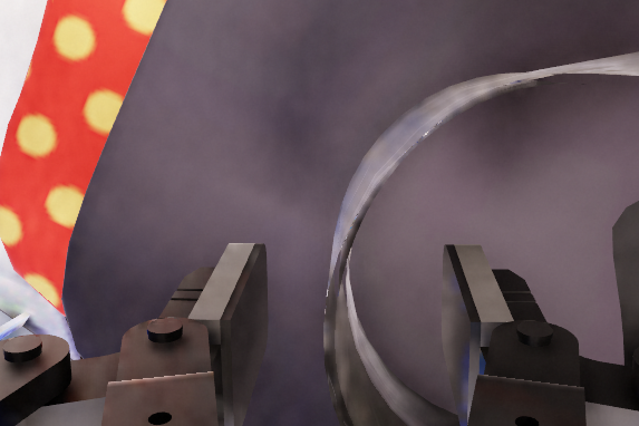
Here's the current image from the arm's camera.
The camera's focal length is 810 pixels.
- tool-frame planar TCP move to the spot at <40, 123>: Left 4 inches and up 0 inches
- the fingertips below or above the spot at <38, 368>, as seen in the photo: Above
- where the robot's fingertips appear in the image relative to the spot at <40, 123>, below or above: Below
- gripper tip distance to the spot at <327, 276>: 2 inches
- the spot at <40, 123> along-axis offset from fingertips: 4 inches
